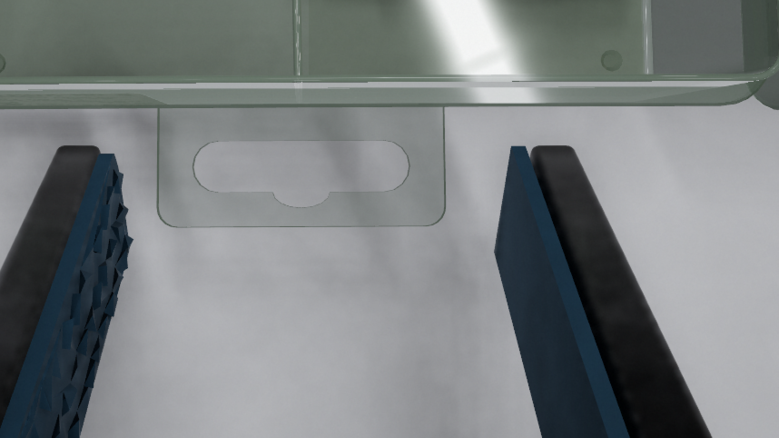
(1) Could you tell me how far to the left or right the spot at 363,253 is from the fingers (millimetres)? Format: JSON Use signs: + is right.
Solution: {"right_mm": 9}
(2) how far ahead along the gripper direction is the spot at 363,253
In millimetres, please. Format: JSON
Solution: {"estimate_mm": 17}
(3) How far is the spot at 312,174 in front of your fingers, counting only the gripper's forward direction (millimetres)? Format: JSON
Solution: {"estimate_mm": 26}
